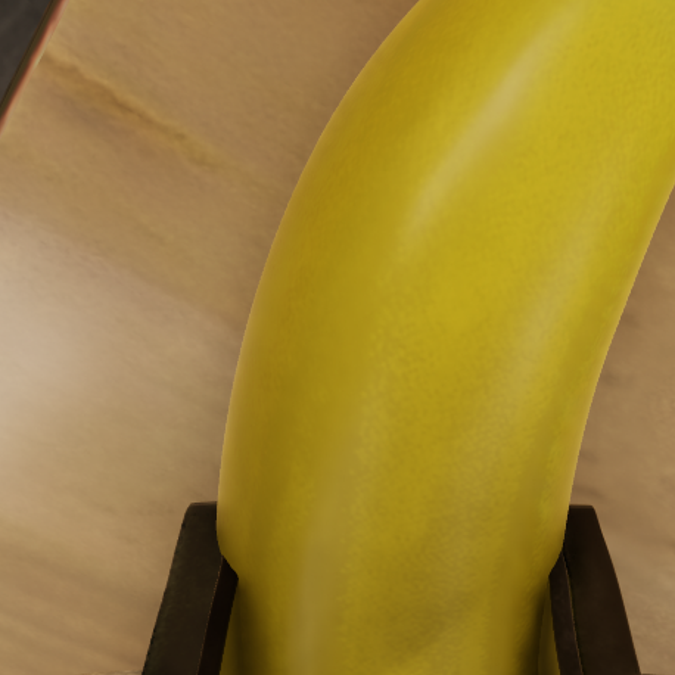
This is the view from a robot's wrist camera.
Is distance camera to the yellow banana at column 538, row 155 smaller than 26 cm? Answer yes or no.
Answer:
yes
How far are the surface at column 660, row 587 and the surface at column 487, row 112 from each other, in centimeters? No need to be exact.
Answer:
Best guess: 10 cm.
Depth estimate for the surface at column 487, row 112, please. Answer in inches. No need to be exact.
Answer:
Its depth is about 4 in.
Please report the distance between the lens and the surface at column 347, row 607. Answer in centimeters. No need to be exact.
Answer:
About 13 cm from the camera.
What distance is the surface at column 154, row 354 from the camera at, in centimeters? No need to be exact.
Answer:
18 cm, roughly.
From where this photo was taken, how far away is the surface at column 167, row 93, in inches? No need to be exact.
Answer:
6 in, roughly.
